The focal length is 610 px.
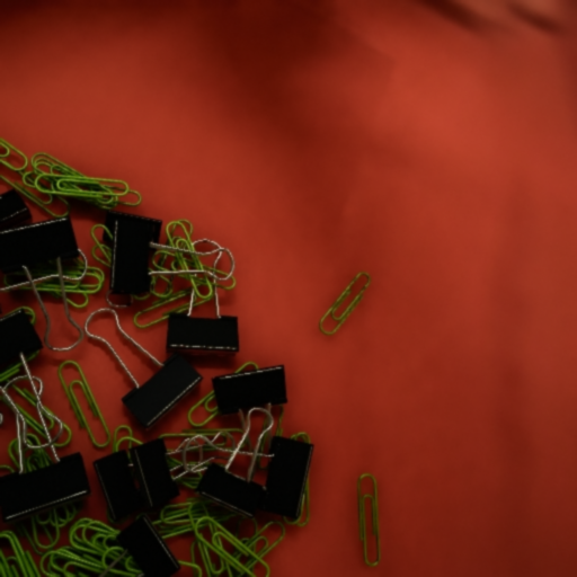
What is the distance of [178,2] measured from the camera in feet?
0.832

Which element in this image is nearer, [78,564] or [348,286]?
[78,564]

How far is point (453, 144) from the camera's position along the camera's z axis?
27.3 cm

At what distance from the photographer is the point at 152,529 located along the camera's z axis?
0.185m

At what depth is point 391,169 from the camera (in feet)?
0.855

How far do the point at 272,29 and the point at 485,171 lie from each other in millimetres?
113

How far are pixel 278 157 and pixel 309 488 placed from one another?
0.423ft

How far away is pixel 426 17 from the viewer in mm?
288

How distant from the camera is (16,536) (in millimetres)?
184

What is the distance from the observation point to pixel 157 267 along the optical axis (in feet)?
0.706

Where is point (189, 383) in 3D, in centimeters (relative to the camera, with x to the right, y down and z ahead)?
(-3.3, 3.2, 20.6)

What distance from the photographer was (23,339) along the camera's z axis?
0.194 metres

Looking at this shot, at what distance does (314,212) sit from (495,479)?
0.415ft

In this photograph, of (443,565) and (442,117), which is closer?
(443,565)

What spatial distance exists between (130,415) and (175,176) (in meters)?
0.091

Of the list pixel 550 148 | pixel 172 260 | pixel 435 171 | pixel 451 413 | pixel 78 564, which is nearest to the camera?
pixel 78 564

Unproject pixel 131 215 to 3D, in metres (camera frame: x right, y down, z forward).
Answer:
(-0.056, -0.026, 0.216)

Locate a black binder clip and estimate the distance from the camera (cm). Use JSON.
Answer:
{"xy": [157, 468], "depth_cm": 19.4}
